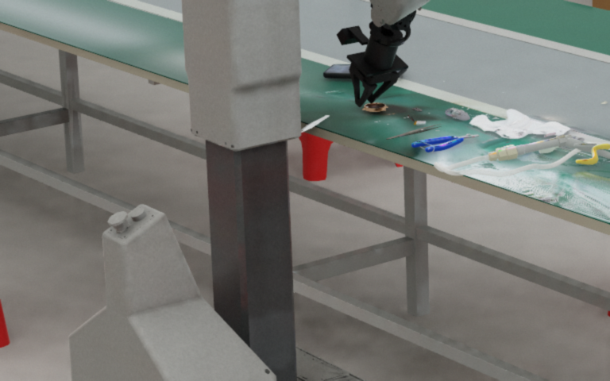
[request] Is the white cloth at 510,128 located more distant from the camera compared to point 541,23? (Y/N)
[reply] N
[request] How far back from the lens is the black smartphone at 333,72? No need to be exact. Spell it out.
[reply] sixteen feet
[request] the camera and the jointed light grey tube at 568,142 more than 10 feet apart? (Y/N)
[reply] Y
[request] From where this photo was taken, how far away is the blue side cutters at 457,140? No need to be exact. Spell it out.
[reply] fourteen feet
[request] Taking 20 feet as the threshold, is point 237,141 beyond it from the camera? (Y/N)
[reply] N
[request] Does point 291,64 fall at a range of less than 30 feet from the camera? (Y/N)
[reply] Y
